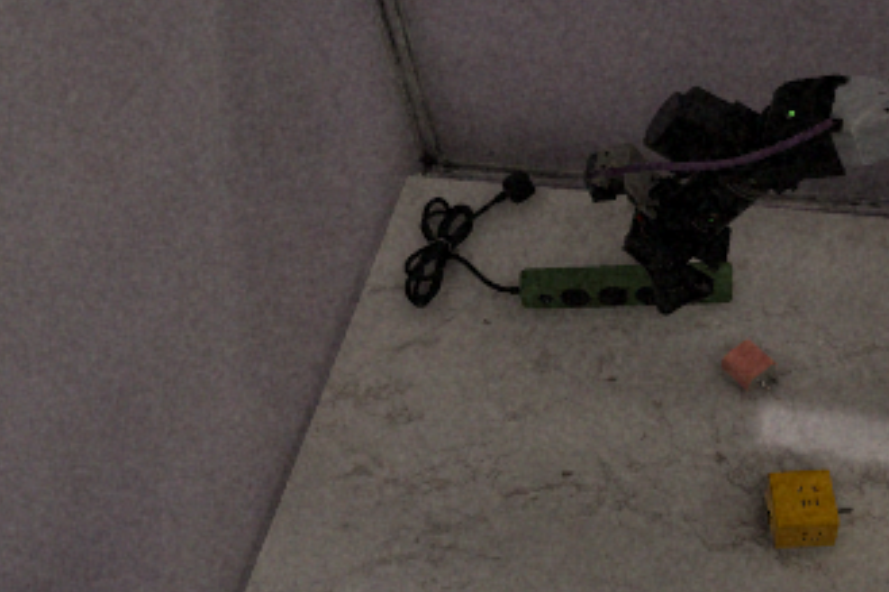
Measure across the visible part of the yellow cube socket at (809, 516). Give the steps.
True size ≈ 7.5 cm
Endpoints: (806, 470), (812, 545)
Size in the image = √((812 - 806)² + (545 - 470)²) = 75 px
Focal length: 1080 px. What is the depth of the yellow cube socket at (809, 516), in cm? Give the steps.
Distance from the camera = focal length × true size / size in the image = 1080 × 7.5 / 75 = 108.0 cm
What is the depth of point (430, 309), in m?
1.36
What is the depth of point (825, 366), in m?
1.20
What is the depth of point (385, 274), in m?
1.42
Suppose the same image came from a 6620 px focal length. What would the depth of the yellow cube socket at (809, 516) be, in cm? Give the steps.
Distance from the camera = focal length × true size / size in the image = 6620 × 7.5 / 75 = 662.0 cm
